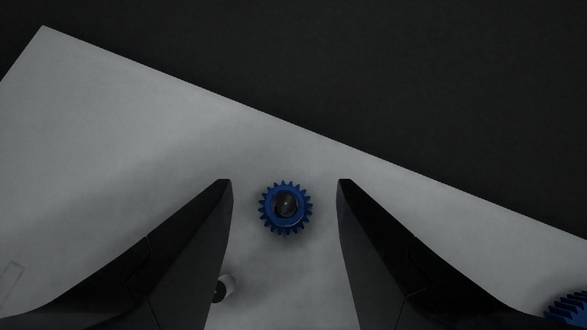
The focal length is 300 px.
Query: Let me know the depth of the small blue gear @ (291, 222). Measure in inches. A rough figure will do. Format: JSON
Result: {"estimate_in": 4}
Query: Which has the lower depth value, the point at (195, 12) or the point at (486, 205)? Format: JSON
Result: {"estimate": "point at (486, 205)"}
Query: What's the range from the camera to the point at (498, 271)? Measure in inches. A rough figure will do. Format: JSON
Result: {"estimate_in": 5}
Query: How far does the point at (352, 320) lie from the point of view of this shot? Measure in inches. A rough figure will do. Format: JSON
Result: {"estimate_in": 5}
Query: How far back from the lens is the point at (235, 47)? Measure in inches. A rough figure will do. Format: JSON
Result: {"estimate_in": 6}
